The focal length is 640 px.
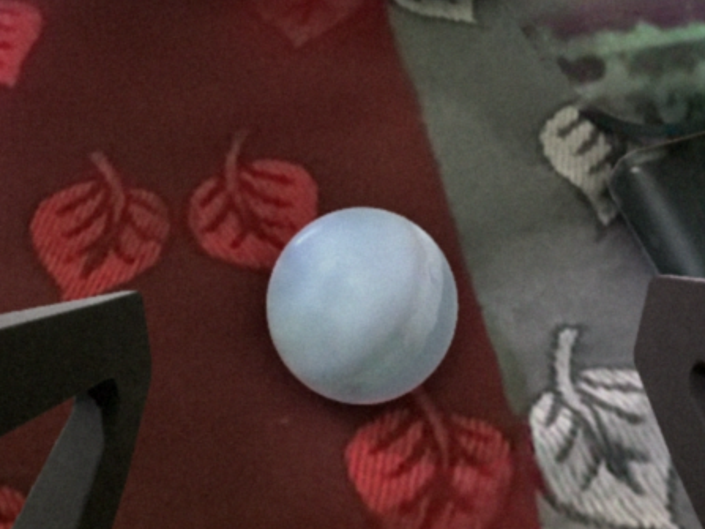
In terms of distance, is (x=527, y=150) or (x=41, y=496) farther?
(x=527, y=150)

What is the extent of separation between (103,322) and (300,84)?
197 mm

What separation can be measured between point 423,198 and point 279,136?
0.060 metres

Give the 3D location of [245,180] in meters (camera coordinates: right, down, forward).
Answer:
(-0.040, -0.031, 0.240)

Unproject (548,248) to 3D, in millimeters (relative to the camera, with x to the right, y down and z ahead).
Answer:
(70, -6, 231)

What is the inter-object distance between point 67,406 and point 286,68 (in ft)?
0.501

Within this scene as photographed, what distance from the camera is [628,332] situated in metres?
0.216

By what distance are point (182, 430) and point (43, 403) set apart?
0.459 ft

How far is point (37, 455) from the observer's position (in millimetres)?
191

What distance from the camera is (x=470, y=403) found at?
0.673 feet

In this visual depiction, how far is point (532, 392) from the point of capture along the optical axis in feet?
0.682

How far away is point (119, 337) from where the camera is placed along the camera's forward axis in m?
0.083

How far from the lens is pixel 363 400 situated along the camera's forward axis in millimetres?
188

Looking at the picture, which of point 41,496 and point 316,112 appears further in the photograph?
point 316,112

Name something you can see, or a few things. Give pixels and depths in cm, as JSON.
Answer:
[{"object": "bluish white ball", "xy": [360, 313], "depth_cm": 17.3}]

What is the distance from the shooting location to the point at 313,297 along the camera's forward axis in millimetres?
176

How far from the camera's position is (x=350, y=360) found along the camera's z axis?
0.576 ft

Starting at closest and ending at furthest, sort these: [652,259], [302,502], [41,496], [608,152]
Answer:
[41,496] → [302,502] → [652,259] → [608,152]
